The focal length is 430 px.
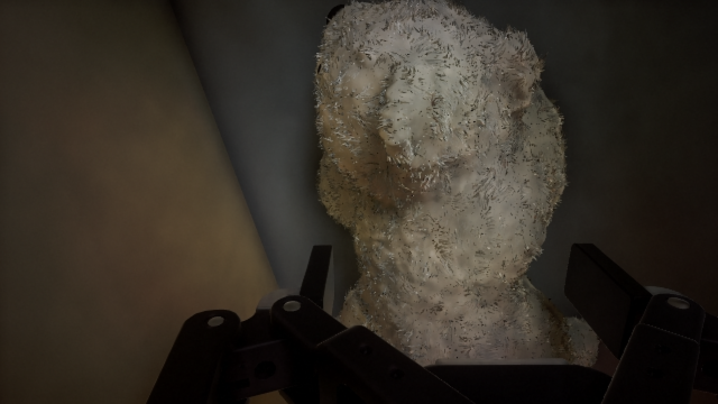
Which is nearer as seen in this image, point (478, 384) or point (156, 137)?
point (478, 384)

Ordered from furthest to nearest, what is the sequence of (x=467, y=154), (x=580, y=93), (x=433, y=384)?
(x=580, y=93) > (x=467, y=154) > (x=433, y=384)

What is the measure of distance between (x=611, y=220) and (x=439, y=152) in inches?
4.79

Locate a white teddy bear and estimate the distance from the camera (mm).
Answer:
[477, 163], 137 mm

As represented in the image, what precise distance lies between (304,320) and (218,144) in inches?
4.68

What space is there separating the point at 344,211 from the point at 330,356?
0.095 metres

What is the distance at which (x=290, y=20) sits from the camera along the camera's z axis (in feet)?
0.618

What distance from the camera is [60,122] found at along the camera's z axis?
0.109 metres

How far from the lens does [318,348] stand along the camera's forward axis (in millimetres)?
94

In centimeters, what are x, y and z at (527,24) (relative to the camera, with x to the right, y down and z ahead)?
(7.1, -7.5, 18.2)

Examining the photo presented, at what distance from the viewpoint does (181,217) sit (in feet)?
0.495

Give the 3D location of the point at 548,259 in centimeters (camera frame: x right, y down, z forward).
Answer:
(9.0, 2.8, 20.5)

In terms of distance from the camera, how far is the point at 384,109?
10.8cm

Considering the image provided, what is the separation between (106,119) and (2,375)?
7.4 centimetres

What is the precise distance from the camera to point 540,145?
16.3 centimetres

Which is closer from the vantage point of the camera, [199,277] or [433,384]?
[433,384]

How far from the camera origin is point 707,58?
180 millimetres

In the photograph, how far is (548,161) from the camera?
162 mm
